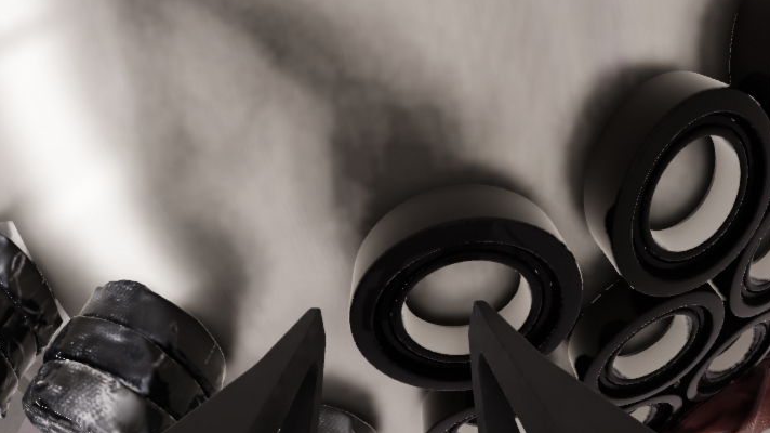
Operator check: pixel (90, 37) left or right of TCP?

left

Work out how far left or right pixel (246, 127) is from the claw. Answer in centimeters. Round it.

left by 4

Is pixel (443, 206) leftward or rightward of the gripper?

right

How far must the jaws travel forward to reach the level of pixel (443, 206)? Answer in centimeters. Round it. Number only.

1

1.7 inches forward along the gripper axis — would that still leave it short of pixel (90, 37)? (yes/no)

No.

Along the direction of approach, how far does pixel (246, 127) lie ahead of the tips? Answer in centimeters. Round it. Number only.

2

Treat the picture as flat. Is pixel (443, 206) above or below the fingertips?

Above.

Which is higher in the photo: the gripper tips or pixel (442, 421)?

The gripper tips.

